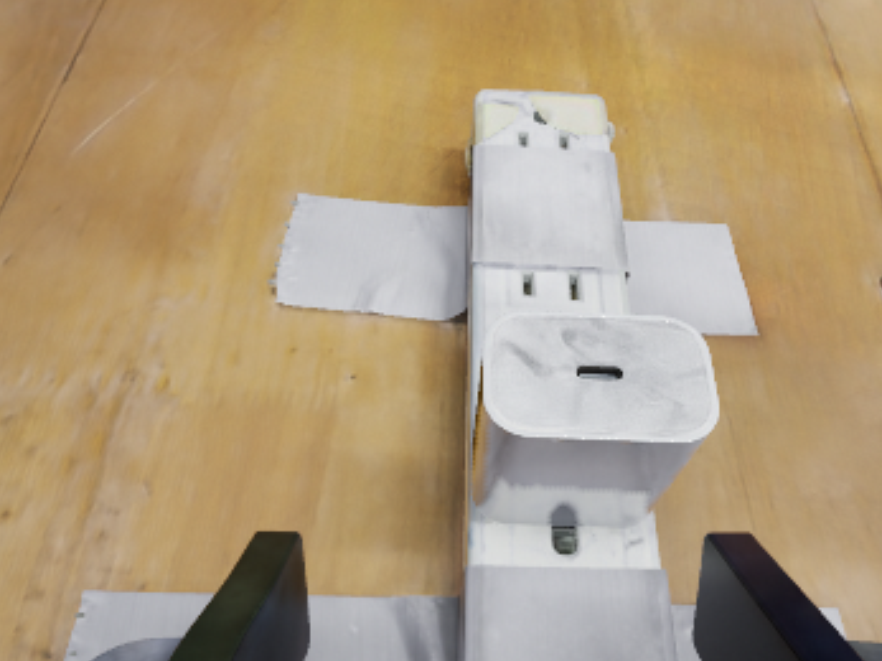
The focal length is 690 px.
What horizontal-and-vertical displacement aligns the gripper with the white charging block at (636, 395)?
=> Slide 2.4 centimeters to the right and 2.9 centimeters up.
Should the TCP slide left or right to align with the duct tape at (570, 209)?
=> Right!
Calculate the tool-frame translation, excluding approach, that aligns the gripper with the point at (301, 199).
=> 6.3 centimeters to the left and 6.3 centimeters up in the gripper frame.
How far forward until the jaws are level with the duct tape at (570, 209)?
=> The duct tape at (570, 209) is 10.1 centimeters ahead.
Camera view: the point at (291, 380) left or right of the gripper?
=> Looks like left.
Give the along-axis distance from the fingertip plane to the white charging block at (636, 395).
=> About 1.0 centimeters, forward only.
In the image, to point at the duct tape at (570, 209), up or down for the end effector?
=> Head up to aim at the duct tape at (570, 209).
What's the camera depth reading for the point at (291, 380)?
=> Roughly 20.3 centimeters from the viewpoint.
